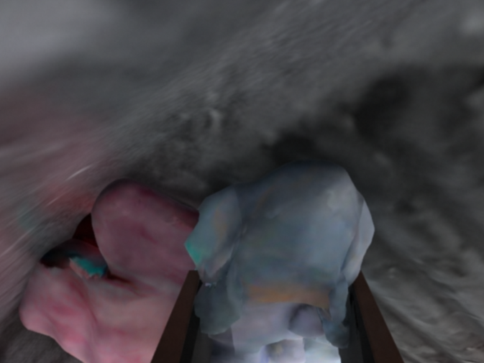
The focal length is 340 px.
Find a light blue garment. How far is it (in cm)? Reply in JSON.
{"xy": [275, 278], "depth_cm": 9.6}
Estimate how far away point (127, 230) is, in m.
0.115
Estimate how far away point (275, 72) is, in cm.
6.8
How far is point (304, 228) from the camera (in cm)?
8.3
